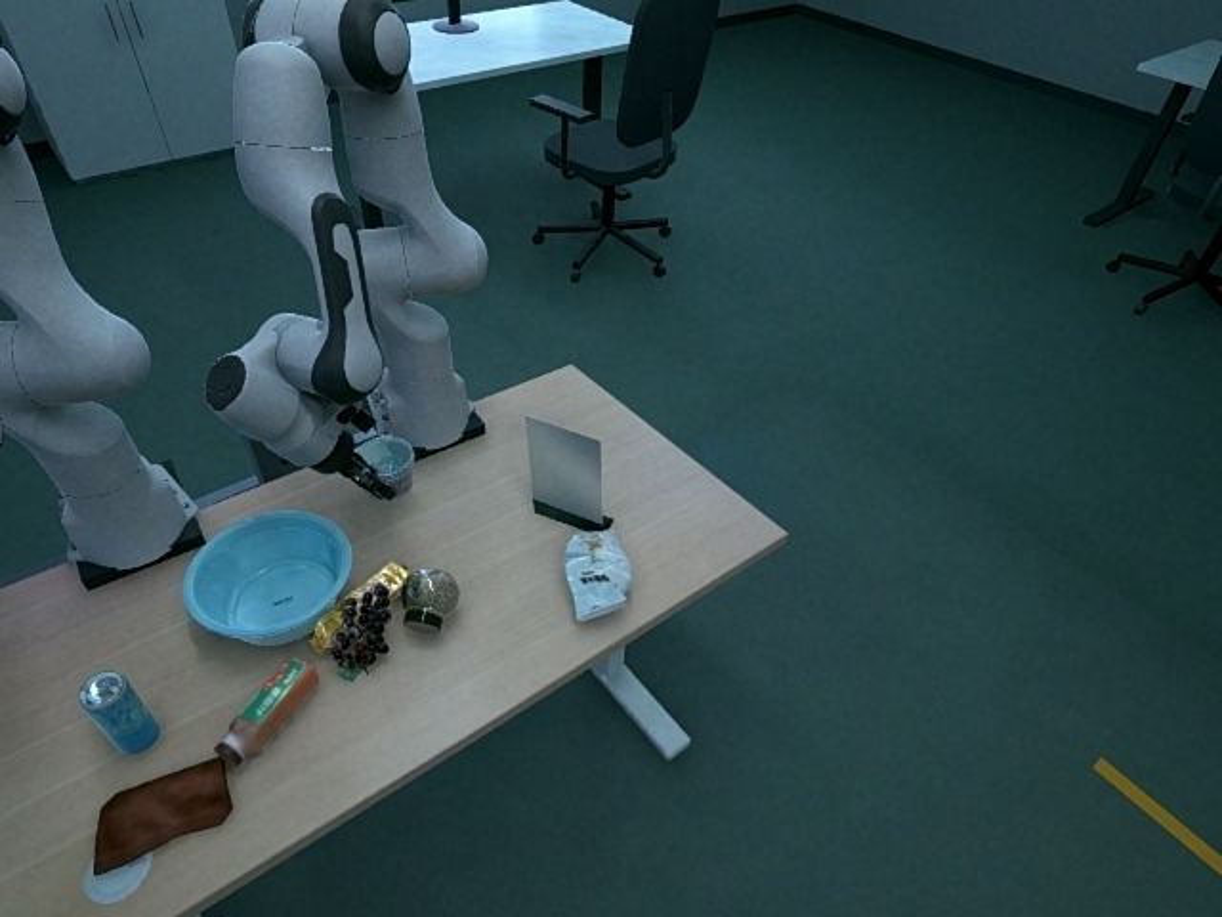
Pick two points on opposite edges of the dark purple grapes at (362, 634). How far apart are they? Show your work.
True size ≈ 12.2 cm
Edge pixels: (354, 679), (370, 592)
Size in the image = √((370 - 354)² + (679 - 592)²) = 88 px
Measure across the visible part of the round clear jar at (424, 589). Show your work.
True size ≈ 8.3 cm
Edge pixels: (403, 584), (459, 599)
Size in the image = √((459 - 403)² + (599 - 584)²) = 58 px
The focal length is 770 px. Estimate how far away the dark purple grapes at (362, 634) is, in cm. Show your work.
Distance from the camera = focal length × true size / size in the image = 770 × 12.2 / 88 = 106.8 cm
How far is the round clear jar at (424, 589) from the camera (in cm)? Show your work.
Distance from the camera = focal length × true size / size in the image = 770 × 8.3 / 58 = 110.2 cm
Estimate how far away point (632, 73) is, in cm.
264.5
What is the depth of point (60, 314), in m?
0.939
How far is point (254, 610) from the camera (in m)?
1.145
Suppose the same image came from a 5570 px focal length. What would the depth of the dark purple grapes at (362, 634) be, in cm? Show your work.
Distance from the camera = focal length × true size / size in the image = 5570 × 12.2 / 88 = 772.2 cm
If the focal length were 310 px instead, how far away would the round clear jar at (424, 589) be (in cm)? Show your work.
Distance from the camera = focal length × true size / size in the image = 310 × 8.3 / 58 = 44.4 cm
